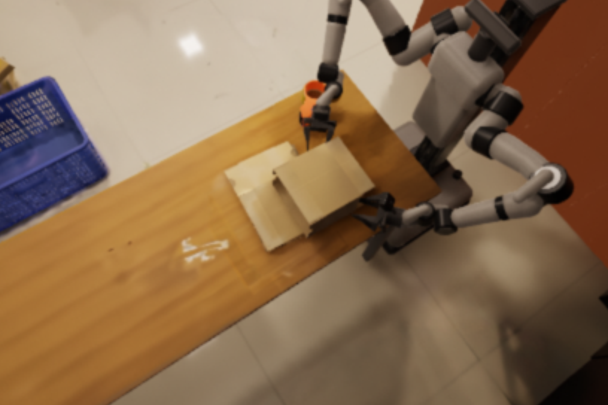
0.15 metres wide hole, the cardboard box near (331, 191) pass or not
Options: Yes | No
No
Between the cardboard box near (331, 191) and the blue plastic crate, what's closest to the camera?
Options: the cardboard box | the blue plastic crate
the cardboard box
